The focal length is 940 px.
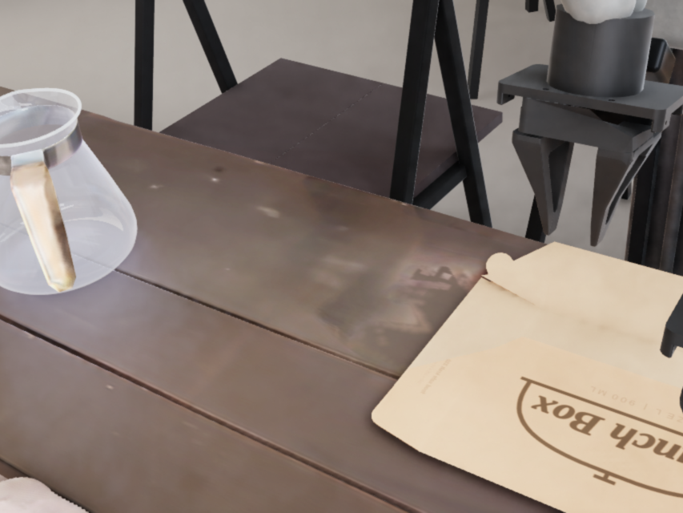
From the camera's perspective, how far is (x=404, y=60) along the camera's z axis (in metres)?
2.52

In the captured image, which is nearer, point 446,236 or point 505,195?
point 446,236

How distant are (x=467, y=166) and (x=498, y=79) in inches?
45.27

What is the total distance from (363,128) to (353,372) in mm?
813

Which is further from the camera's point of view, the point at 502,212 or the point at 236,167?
the point at 502,212

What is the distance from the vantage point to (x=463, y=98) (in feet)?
3.96

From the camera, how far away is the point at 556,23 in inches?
21.78

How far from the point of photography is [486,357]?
1.943 feet

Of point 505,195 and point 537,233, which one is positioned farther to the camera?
point 505,195

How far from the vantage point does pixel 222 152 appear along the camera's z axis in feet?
2.75

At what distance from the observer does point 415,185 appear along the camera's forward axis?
1.23m

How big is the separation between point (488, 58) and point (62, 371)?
2.04 m

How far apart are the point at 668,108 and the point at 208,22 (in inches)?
40.00

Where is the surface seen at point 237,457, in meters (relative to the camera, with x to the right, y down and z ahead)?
(-0.061, 0.117, 0.548)

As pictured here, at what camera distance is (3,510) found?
50.5cm

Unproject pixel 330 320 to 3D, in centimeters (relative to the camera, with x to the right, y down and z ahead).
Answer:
(-0.8, 4.3, 64.0)

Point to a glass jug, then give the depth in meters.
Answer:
[35, 181], 0.604 meters

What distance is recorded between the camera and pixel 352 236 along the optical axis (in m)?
0.72
